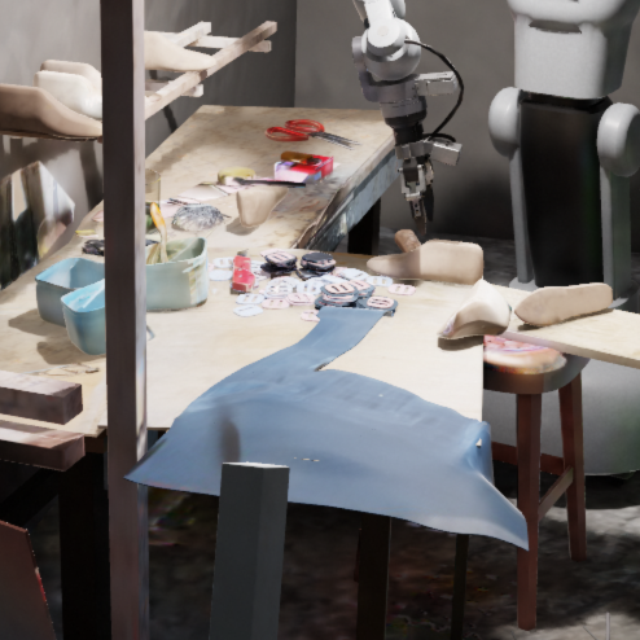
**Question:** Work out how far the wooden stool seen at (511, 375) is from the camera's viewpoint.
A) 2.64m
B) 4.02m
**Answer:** A

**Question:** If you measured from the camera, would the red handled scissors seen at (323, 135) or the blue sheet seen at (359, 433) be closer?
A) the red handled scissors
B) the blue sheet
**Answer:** B

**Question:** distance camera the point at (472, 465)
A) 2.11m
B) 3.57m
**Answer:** A

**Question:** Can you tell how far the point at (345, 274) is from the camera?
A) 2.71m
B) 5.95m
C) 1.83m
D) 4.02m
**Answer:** A

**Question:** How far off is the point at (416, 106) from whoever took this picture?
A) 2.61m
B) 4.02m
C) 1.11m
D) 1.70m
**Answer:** A

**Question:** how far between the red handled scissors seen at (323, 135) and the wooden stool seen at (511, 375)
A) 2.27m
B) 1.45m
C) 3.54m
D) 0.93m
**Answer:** D

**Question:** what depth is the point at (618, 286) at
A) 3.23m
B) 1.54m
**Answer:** A

